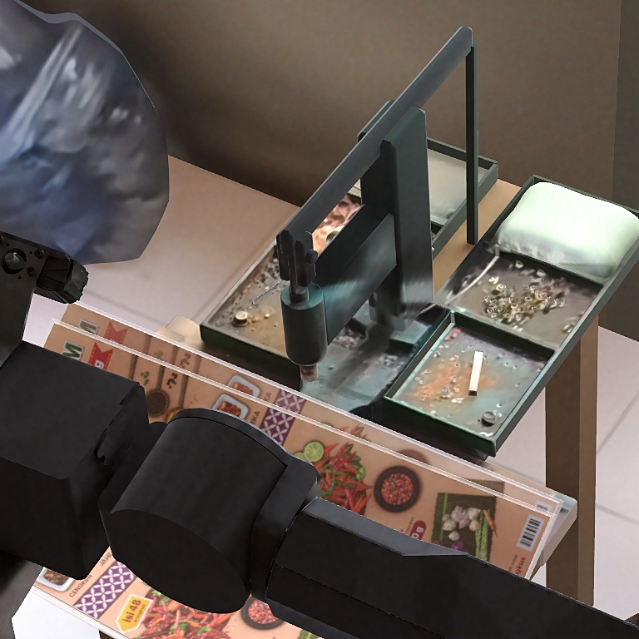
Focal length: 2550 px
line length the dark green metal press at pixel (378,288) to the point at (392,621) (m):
0.80
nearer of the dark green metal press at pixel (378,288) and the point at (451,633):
point at (451,633)
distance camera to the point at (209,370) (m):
2.54
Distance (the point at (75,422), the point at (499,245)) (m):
0.89
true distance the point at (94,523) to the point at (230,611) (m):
0.12
